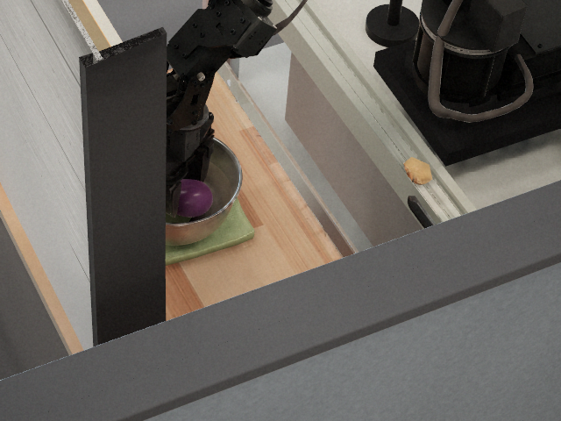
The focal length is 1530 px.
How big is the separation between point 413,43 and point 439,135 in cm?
12.8

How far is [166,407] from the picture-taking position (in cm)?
102.1

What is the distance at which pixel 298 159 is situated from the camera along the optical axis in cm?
192.5

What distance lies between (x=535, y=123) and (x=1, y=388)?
27.23 inches

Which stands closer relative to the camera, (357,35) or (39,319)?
(39,319)

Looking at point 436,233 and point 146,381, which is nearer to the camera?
point 146,381

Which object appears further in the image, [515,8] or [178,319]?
[515,8]

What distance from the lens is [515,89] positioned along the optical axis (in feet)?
4.90

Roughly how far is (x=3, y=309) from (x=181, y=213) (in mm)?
288

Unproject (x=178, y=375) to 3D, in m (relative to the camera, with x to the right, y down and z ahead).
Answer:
(-0.069, 0.112, 1.030)

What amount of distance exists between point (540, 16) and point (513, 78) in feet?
0.24

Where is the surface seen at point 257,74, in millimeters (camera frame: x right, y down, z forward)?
(-31, -180, 2019)

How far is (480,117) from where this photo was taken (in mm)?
1404

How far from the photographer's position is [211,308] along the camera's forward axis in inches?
42.09

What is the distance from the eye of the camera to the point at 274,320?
106.6 centimetres

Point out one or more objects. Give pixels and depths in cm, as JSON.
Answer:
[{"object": "kitchen furniture", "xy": [95, 9], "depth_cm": 170.5}]

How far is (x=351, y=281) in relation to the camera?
3.586 feet

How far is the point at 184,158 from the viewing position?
4.388 feet
